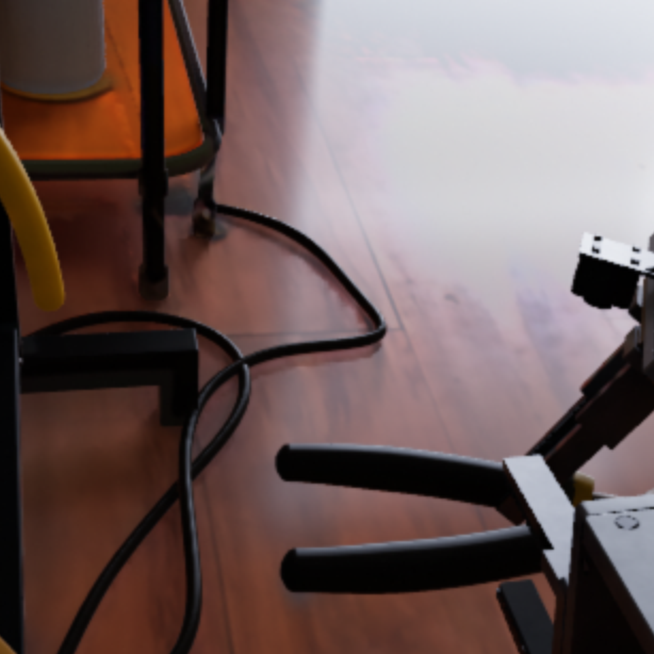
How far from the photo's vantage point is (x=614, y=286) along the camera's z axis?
0.479m

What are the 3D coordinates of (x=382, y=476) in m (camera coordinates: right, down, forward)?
(0.024, 0.065, 0.536)

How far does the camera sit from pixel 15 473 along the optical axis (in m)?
0.780

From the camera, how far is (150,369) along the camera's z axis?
3.126ft

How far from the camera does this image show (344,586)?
46.1cm

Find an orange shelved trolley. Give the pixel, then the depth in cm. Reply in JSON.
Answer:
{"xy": [116, 109], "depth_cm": 117.1}

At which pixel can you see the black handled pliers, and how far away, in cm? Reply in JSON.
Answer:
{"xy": [367, 578], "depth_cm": 46.1}

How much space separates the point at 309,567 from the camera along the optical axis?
0.458 m

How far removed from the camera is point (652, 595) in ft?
0.786

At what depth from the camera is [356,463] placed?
53.6 cm

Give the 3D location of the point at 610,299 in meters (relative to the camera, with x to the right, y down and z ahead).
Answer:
(0.111, -0.011, 0.482)

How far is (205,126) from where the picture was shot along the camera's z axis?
1154 millimetres
